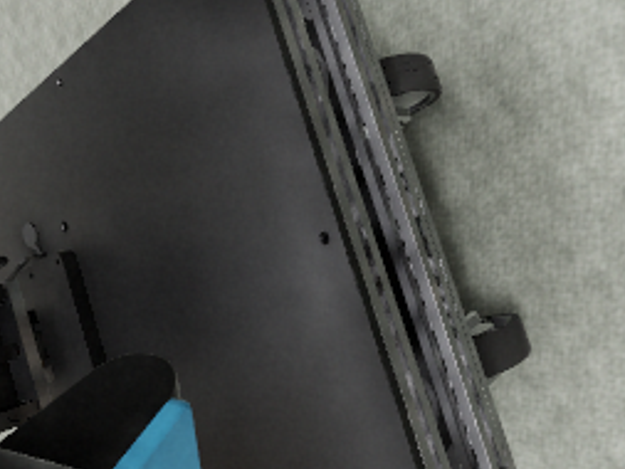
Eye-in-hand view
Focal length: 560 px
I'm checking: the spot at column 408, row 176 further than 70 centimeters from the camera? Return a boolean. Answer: False
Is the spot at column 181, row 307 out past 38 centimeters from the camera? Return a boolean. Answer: True
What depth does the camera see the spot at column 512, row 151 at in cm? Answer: 67.1 centimeters
